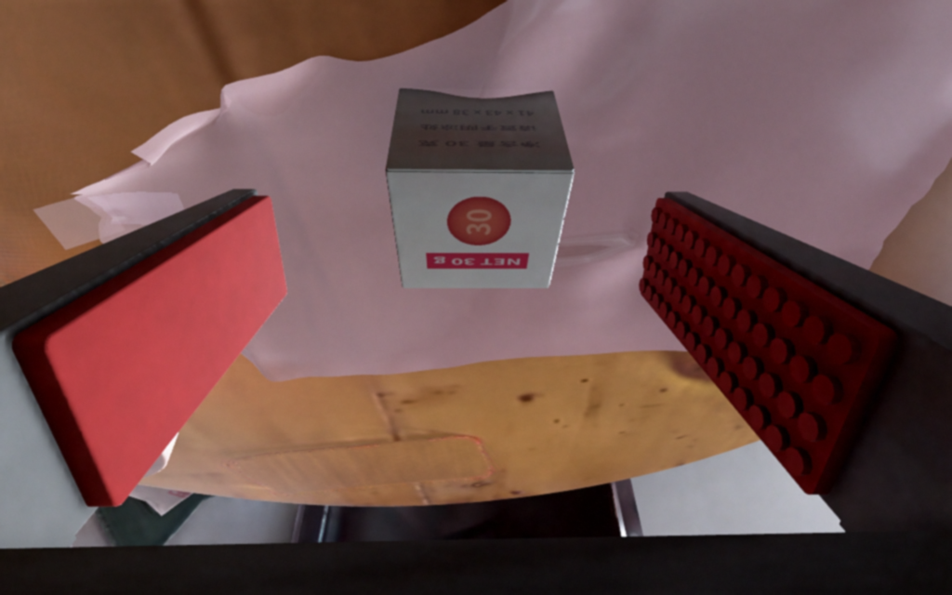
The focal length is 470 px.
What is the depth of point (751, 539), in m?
0.024
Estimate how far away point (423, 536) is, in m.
0.775
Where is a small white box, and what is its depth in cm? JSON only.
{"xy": [509, 198], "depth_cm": 11.2}
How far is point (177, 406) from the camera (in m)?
0.061
